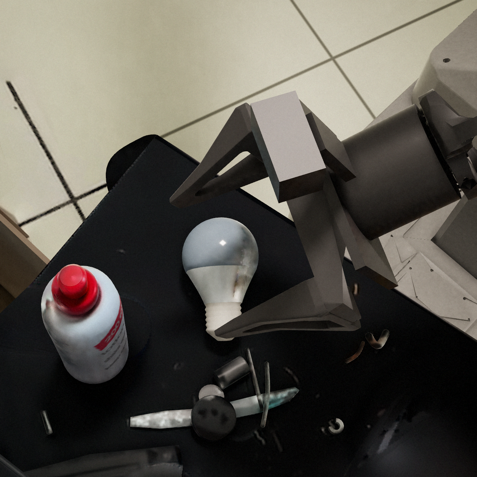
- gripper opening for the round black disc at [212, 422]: 3.1 cm
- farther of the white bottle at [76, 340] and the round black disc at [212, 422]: The round black disc
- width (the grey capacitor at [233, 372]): 1.4 cm
